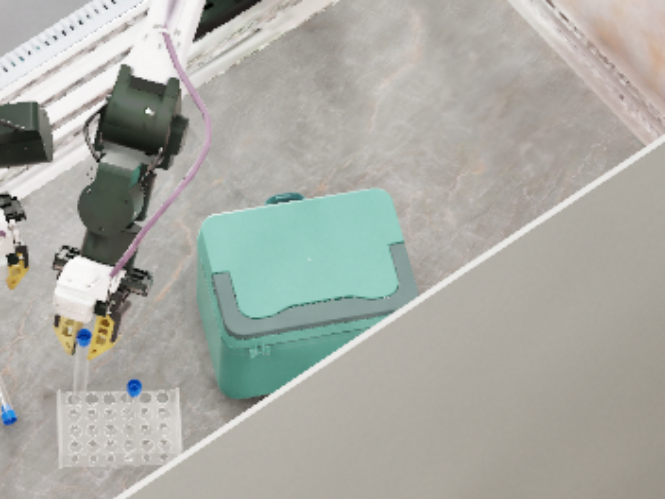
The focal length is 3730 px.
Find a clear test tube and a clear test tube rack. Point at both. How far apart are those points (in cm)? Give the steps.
Clear test tube: pixel (2, 392), depth ≈ 399.6 cm
Clear test tube rack: pixel (153, 430), depth ≈ 395.5 cm
Offset across the image ≈ 16.6 cm
Depth offset = 399.6 − 395.5 = 4.1 cm
Straight-line distance = √(offset across the image² + depth offset²) = √(16.6² + 4.1²) = 17.1 cm
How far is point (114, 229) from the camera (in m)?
3.692
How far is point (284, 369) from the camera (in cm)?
396.2
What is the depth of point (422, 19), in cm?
424.9
